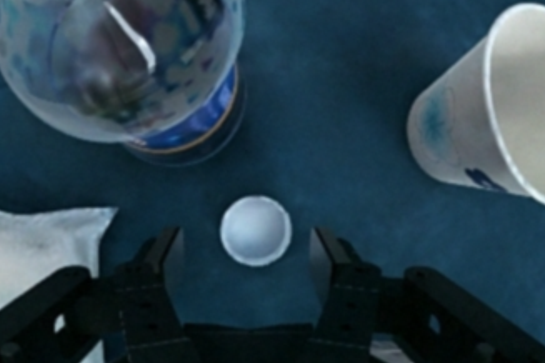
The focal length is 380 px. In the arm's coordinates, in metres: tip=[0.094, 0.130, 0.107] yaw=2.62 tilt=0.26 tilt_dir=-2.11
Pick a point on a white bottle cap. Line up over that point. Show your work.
White bottle cap: at (244, 222)
Spot straight below the gripper: (246, 244)
Error right in the picture ≈ -0.002 m
Error up in the picture ≈ 0.011 m
Picture right, in the arm's axes = (cos(yaw), sin(yaw)) = (cos(2.62), sin(2.62)) = (-0.867, 0.498)
Picture up, in the arm's axes = (-sin(yaw), cos(yaw)) = (-0.498, -0.867)
Move = error right × picture right + error up × picture up = -0.002 × (-0.867, 0.498) + 0.011 × (-0.498, -0.867) = (-0.004, -0.011) m
Goal = tip + move = (0.094, 0.130) + (-0.004, -0.011) = (0.090, 0.119) m
Length of the move = √((-0.004)² + (-0.011)²) = 0.012 m
Lined up already (within 0.02 m)? 0.012 < 0.02, so yes
